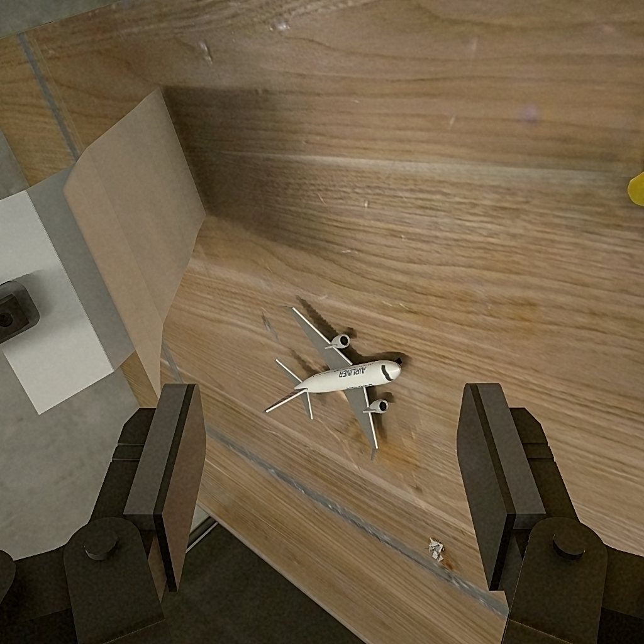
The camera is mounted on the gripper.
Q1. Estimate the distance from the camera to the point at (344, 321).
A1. ~478 millimeters

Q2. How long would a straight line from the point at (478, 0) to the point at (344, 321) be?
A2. ~246 millimeters

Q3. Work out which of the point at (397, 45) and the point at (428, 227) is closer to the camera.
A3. the point at (397, 45)

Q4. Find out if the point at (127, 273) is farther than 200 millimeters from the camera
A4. yes

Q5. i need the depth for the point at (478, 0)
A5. ~274 millimeters

